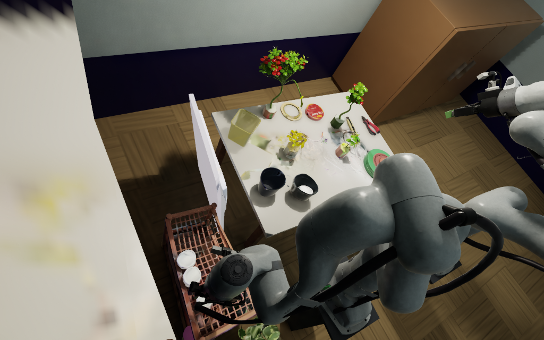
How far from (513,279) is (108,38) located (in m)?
2.490

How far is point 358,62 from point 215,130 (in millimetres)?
1015

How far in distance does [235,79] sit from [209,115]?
0.816ft

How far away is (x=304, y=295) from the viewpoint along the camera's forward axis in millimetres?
666

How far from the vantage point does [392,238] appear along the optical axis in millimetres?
553

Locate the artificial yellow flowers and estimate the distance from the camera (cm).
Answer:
(290,152), 131.3 cm

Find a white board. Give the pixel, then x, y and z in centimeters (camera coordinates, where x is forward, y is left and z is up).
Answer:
[204,159], at (121.4, 25.2, 3.9)

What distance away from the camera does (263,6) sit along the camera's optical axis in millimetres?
1478

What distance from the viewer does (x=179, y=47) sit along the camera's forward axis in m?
1.450

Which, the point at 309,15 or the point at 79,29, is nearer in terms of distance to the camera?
the point at 79,29

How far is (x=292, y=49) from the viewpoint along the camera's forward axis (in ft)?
6.069

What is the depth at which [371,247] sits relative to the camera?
89.9cm

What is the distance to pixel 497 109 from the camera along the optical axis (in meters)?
1.048

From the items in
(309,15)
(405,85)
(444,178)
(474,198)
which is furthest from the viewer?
(444,178)

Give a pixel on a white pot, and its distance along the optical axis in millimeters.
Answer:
(182, 258), 1057 millimeters

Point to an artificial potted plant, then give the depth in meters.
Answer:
[339,122], 1.481 meters

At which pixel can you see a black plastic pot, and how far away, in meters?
[297,195], 1.230 meters

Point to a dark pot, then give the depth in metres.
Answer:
(273,177), 1.234 metres

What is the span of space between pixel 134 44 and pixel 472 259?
2.126 metres

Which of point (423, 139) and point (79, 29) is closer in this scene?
point (79, 29)

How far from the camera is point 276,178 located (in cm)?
123.2

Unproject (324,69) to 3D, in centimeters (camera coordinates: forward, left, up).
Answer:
(222.1, -36.0, 68.1)

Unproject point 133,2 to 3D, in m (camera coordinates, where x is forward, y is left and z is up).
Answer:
(1.172, 0.499, 0.600)
